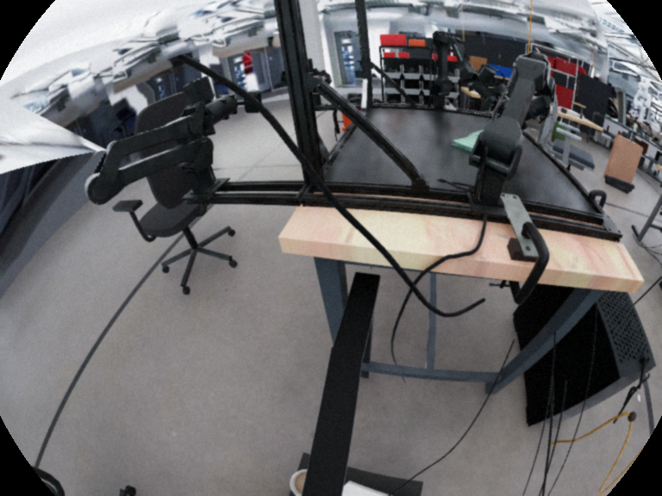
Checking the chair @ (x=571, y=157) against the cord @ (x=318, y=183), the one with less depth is the cord.
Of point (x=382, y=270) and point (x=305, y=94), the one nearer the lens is point (x=305, y=94).
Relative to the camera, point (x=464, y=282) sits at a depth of 131.0 centimeters.
